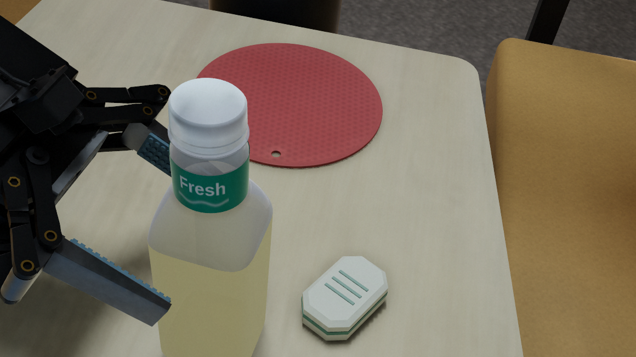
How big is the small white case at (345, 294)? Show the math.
True size: about 6.6 cm
Edge pixels: (311, 329), (375, 265)
Size in the image = sqrt((375 - 311)^2 + (329 - 265)^2) = 91 px
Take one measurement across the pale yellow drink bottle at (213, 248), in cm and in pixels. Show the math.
True size: about 7.3 cm
Edge pixels: (148, 244), (270, 252)
Size in the image = sqrt((270 - 148)^2 + (252 - 244)^2) = 122 px
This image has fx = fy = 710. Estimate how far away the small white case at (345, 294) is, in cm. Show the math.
Distance = focal length * true size / size in the image = 710 * 6.6 / 91 = 51.5 cm
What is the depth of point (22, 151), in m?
0.366
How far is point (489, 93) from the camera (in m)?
1.353
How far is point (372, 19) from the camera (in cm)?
209.3
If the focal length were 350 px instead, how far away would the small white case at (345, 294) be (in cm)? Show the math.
Distance = focal length * true size / size in the image = 350 * 6.6 / 91 = 25.4 cm
